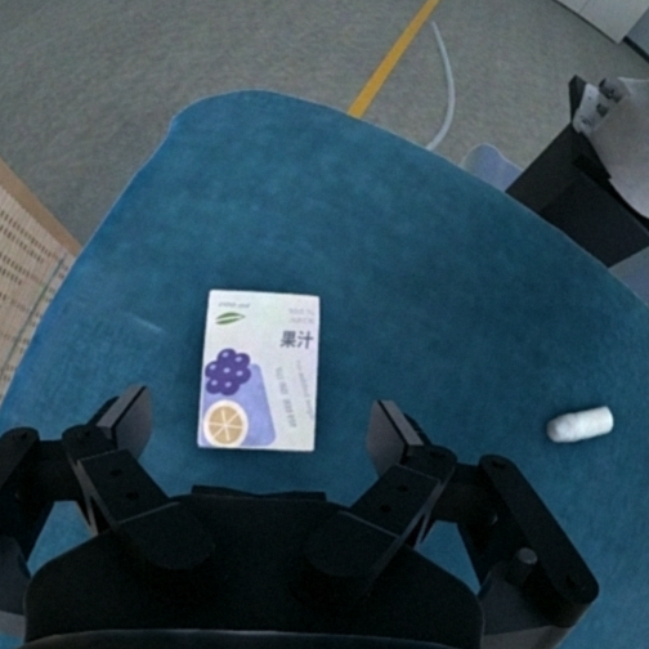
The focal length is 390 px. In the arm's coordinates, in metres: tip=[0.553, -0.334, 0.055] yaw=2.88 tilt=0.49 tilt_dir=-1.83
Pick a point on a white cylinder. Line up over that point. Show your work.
White cylinder: at (599, 424)
Spot straight below the gripper: (259, 416)
Gap right in the picture ≈ 0.271 m
Gap up in the picture ≈ -0.001 m
Picture right, in the arm's axes = (cos(yaw), sin(yaw)) = (cos(2.88), sin(2.88)) = (-0.966, 0.259)
Picture up, in the arm's axes = (-sin(yaw), cos(yaw)) = (-0.259, -0.966)
Move = gap right × picture right + gap up × picture up = 0.271 × (-0.966, 0.259) + (-0.001) × (-0.259, -0.966) = (-0.262, 0.071) m
Goal = tip + move = (0.553, -0.334) + (-0.262, 0.071) = (0.291, -0.263) m
Length of the move = √((-0.262)² + 0.071²) = 0.271 m
Lined up before the move (within 0.02 m)? 0.271 ≥ 0.02, so no
